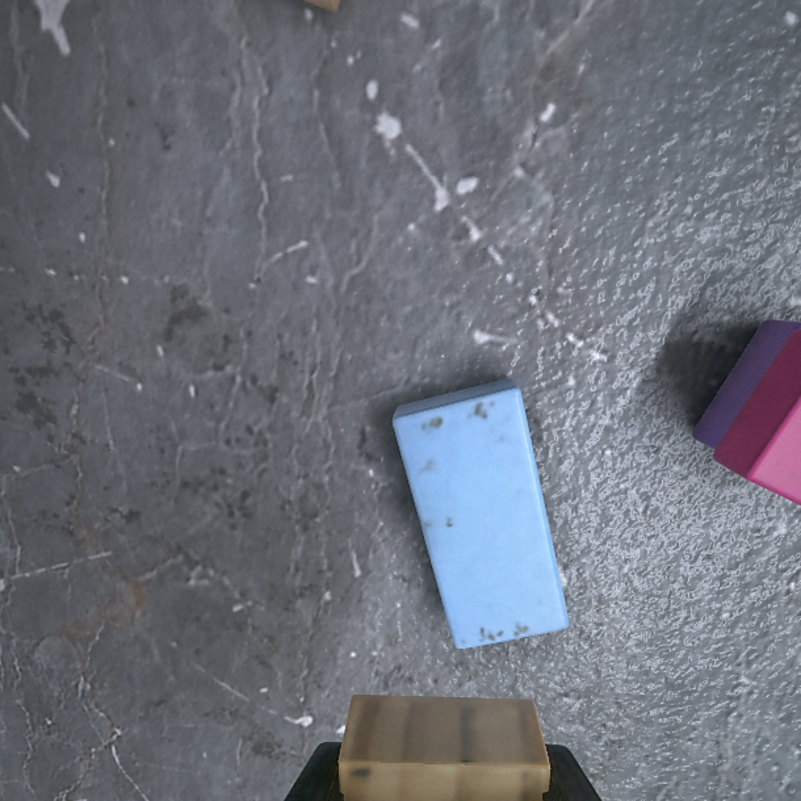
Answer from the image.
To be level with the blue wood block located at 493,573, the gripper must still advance 5 cm.
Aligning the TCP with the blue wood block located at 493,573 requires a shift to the right.
